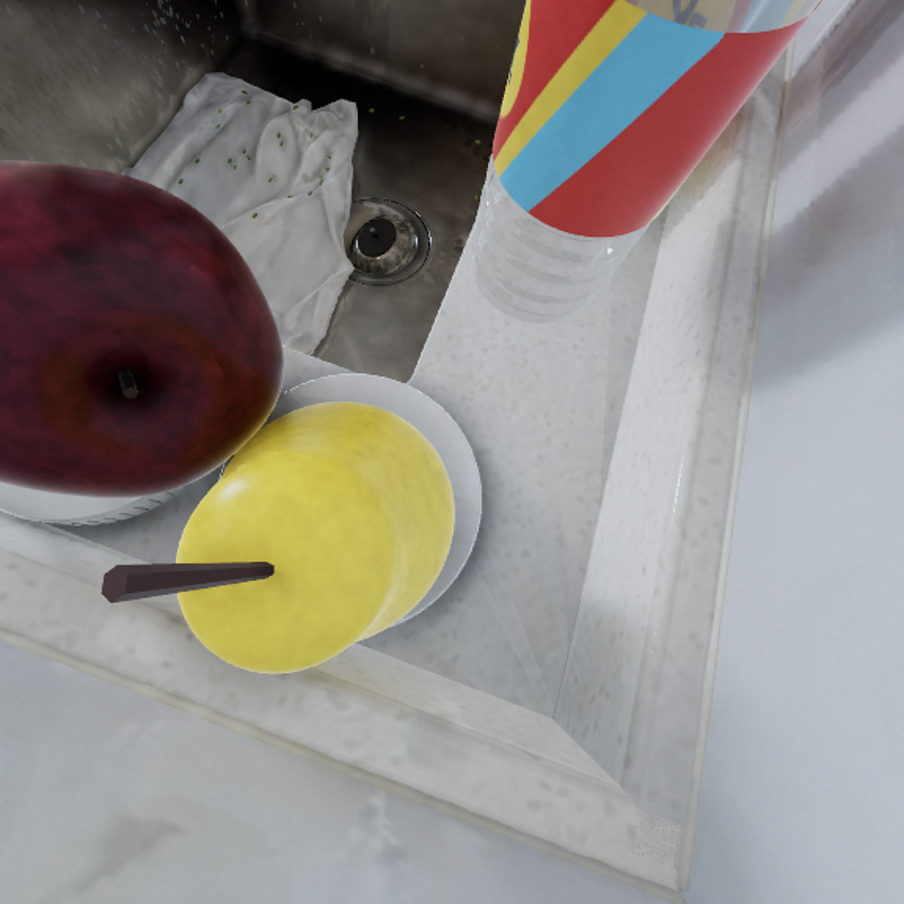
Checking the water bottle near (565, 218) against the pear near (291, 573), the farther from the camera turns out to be the water bottle.
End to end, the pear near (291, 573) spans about sixty-four millimetres.
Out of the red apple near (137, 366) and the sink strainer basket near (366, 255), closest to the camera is the red apple.
